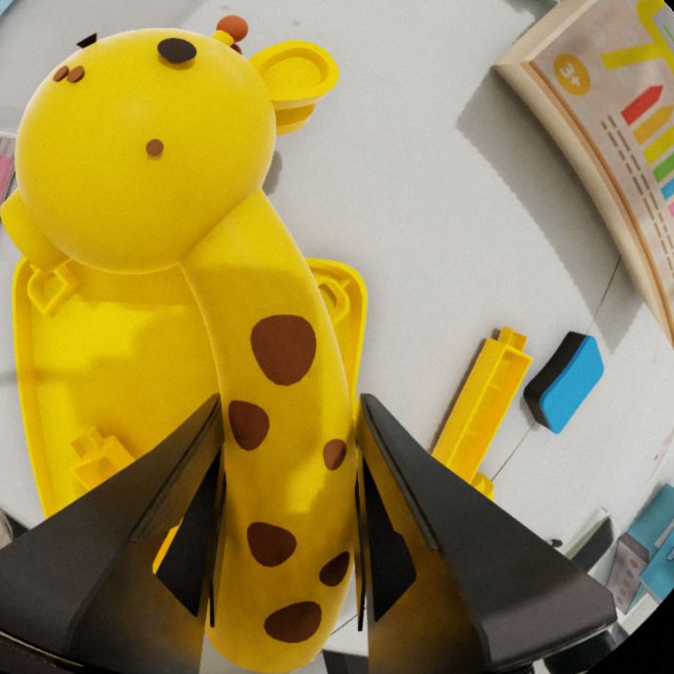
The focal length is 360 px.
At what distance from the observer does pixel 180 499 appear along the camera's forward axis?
2.15 inches

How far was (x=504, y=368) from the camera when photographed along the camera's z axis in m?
0.160

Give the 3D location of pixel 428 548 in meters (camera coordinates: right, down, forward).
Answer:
(0.013, 0.028, 0.042)

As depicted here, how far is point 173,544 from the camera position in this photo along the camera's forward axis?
0.073 meters

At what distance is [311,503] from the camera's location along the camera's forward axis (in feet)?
0.255

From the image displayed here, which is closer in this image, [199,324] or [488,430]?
[199,324]

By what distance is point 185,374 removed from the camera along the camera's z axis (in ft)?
0.405

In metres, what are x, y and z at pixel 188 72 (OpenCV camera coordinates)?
(-0.023, -0.046, 0.046)

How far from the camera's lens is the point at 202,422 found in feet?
0.251

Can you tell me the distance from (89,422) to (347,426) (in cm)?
10.5

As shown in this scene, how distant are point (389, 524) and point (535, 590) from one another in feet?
0.178

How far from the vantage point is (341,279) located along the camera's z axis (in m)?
0.132

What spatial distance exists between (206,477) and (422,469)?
56 millimetres

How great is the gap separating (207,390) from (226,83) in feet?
0.342

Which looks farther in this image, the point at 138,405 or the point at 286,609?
the point at 138,405

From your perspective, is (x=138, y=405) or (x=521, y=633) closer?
(x=521, y=633)

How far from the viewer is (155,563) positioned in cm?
11.8
